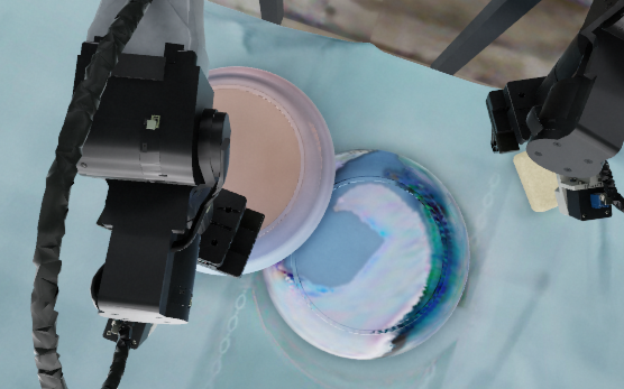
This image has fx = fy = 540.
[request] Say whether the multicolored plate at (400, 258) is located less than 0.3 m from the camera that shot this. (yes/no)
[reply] No
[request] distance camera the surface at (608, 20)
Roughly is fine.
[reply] 0.38 m
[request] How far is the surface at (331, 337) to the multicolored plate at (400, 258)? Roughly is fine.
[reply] 0.12 m
